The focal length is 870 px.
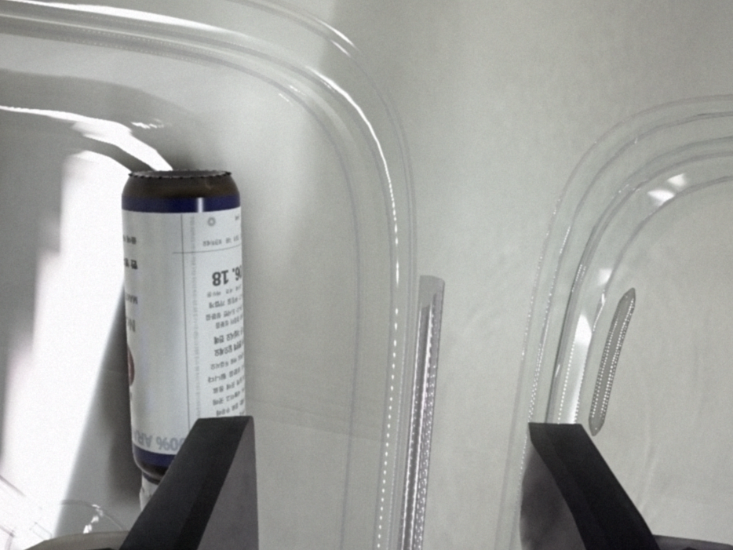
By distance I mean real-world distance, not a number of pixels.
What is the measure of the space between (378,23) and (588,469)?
0.481 feet

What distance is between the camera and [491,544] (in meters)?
0.263

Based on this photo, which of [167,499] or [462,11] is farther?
[462,11]

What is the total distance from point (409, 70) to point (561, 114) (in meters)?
0.054

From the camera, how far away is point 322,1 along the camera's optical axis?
0.672ft

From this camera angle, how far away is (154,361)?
0.175 m

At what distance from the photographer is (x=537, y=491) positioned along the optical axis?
0.096 m

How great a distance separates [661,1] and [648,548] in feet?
0.733

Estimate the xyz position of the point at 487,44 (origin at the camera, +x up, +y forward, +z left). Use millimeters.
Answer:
(62, 231, -32)

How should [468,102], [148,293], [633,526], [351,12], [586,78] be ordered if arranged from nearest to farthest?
[633,526] → [148,293] → [351,12] → [468,102] → [586,78]

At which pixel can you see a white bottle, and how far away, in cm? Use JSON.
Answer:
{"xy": [189, 212], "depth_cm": 16.9}

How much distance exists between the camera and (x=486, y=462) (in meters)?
0.256

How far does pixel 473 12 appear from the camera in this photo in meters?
0.227

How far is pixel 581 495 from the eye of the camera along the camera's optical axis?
0.290 feet

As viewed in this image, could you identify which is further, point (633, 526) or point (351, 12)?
point (351, 12)

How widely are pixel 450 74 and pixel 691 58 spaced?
0.311 ft

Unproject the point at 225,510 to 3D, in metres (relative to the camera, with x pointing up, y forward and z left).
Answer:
(-0.025, 0.093, 0.015)

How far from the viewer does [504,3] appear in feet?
0.761
